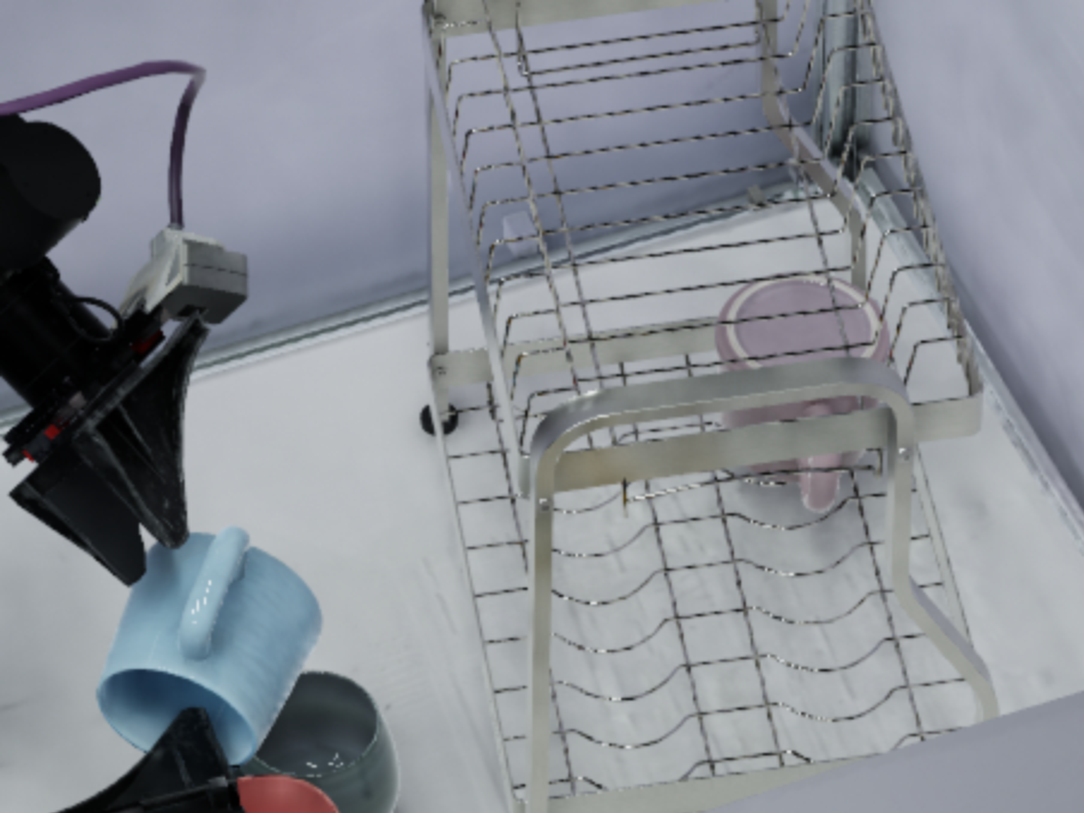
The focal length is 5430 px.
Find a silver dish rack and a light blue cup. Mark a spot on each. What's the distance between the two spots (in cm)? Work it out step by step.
Silver dish rack: pixel (778, 384), depth ≈ 281.6 cm
Light blue cup: pixel (181, 639), depth ≈ 281.2 cm
Offset in the image plane ≈ 33.6 cm
Depth offset = 281.6 − 281.2 = 0.4 cm
Total distance = √(offset in the image plane² + depth offset²) = √(33.6² + 0.4²) = 33.6 cm
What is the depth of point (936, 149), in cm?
344.6
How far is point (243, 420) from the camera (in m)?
3.372
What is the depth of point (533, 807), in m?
3.044
